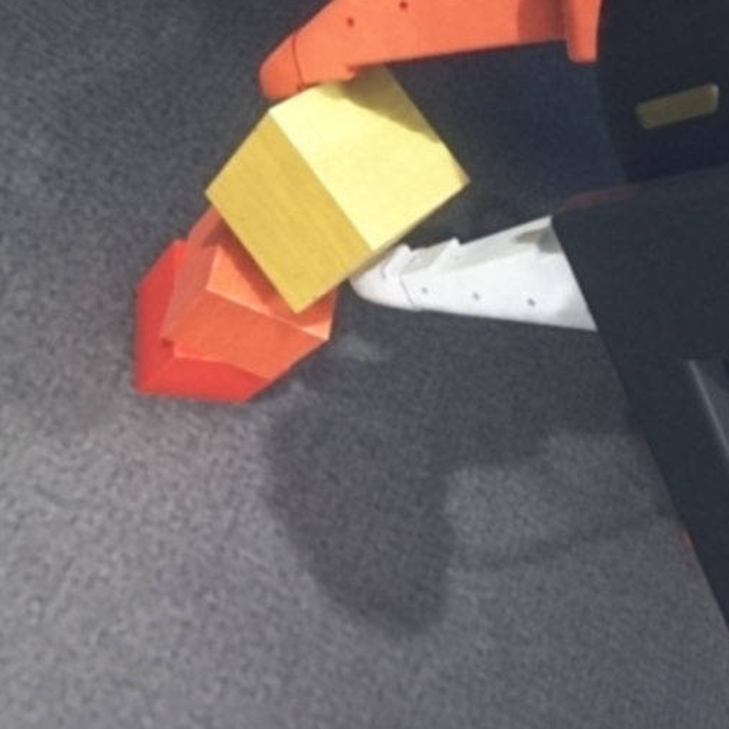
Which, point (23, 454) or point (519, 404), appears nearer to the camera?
point (23, 454)

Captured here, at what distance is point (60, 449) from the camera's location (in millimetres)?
222

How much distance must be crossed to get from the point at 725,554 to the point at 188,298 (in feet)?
0.480

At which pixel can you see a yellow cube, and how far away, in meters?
(331, 188), 0.155 meters

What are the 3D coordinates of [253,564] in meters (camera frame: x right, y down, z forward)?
(-0.028, 0.051, 0.239)

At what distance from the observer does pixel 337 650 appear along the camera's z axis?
0.798ft

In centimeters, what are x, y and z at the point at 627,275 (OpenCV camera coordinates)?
(1.7, -0.6, 6.1)

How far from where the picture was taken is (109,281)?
9.53 inches

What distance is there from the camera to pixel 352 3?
0.483 feet

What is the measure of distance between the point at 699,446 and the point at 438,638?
207 millimetres

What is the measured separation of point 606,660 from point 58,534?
17.0cm

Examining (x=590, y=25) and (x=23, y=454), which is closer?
(x=590, y=25)

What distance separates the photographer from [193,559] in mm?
231

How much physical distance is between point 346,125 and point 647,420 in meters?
0.107

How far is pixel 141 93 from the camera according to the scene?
0.870 feet

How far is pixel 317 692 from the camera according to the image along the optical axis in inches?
9.32

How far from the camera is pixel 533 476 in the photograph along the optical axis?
0.296 metres

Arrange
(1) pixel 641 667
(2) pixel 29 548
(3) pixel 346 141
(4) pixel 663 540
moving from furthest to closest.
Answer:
(4) pixel 663 540 → (1) pixel 641 667 → (2) pixel 29 548 → (3) pixel 346 141
